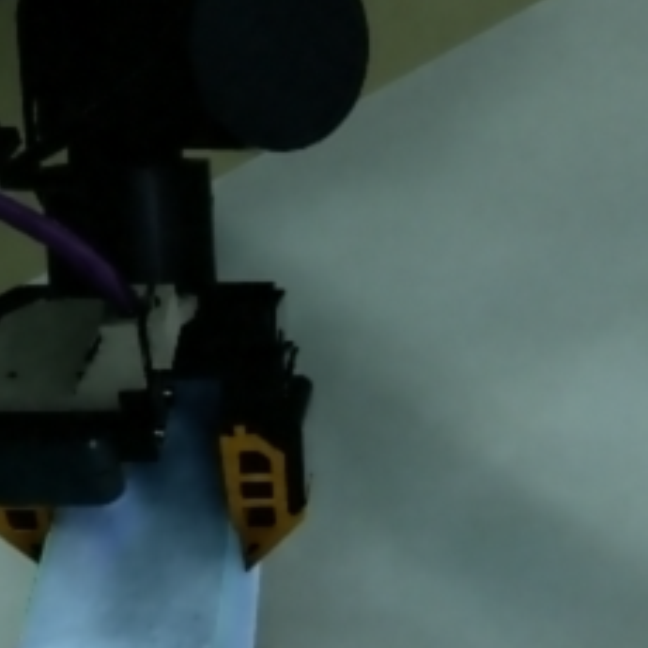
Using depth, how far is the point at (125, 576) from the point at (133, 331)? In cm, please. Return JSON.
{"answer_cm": 11.7}
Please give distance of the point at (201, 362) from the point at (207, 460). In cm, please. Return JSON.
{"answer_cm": 6.2}
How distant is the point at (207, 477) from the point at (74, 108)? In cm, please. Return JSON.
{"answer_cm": 13.6}
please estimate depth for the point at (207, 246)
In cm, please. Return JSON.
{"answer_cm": 41.9}
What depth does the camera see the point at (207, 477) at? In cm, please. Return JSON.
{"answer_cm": 44.4}
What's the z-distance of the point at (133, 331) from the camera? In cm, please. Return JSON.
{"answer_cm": 33.0}
